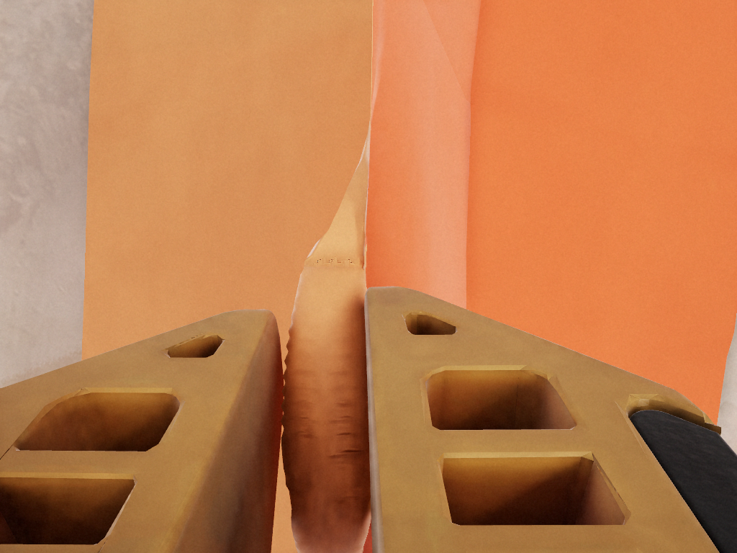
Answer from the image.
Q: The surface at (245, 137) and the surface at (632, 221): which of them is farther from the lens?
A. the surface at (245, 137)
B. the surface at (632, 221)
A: A
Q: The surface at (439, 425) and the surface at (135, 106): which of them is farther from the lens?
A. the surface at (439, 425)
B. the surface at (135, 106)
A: B
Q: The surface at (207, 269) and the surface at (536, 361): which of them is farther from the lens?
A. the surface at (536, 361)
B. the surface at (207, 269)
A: B
